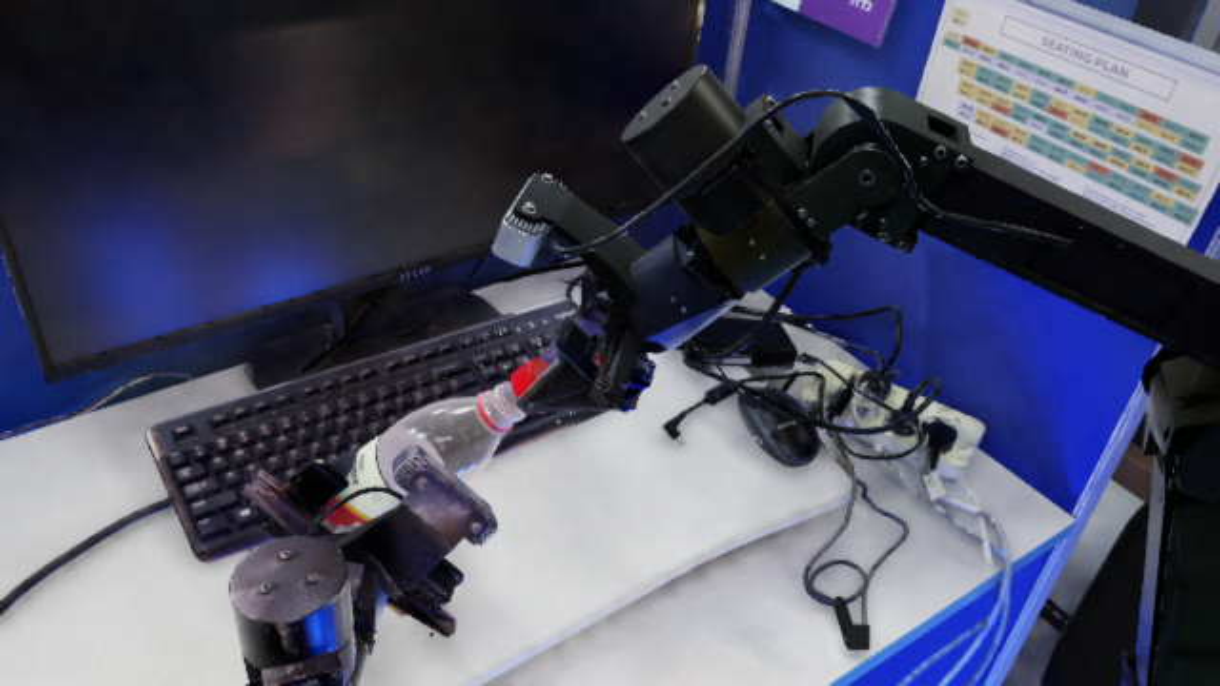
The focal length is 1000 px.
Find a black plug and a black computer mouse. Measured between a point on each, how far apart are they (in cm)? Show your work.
Black plug: at (936, 435), depth ≈ 102.6 cm
Black computer mouse: at (795, 439), depth ≈ 94.7 cm
Gap in the image plane ≈ 15.9 cm
Depth gap = 102.6 - 94.7 = 7.9 cm
Total distance = √(gap in the image plane² + depth gap²) = √(15.9² + 7.9²) = 17.8 cm
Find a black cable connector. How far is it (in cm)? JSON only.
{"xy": [854, 635], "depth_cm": 86.6}
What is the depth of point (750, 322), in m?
1.113
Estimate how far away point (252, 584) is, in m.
0.515
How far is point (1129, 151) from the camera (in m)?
0.857
